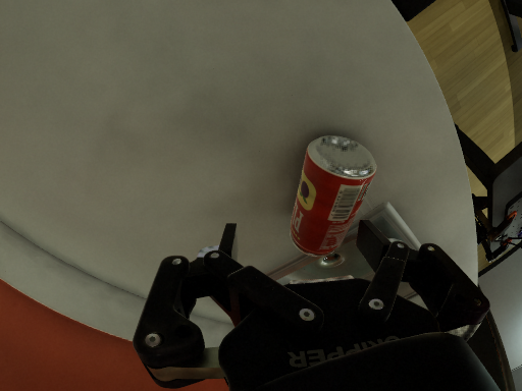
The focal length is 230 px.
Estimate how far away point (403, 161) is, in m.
0.208
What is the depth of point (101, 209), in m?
0.245
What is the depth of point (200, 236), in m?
0.282
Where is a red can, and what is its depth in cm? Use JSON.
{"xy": [319, 197], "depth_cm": 16.9}
